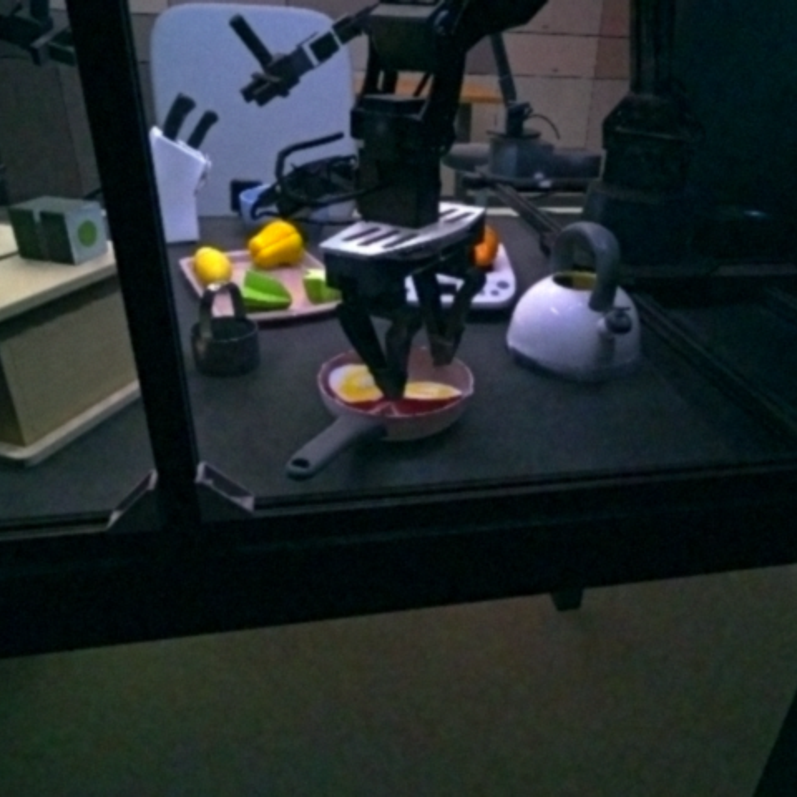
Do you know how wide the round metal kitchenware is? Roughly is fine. 6 centimetres
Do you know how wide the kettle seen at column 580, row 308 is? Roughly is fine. 10 centimetres
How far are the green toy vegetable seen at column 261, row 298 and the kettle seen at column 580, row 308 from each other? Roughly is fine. 31 centimetres
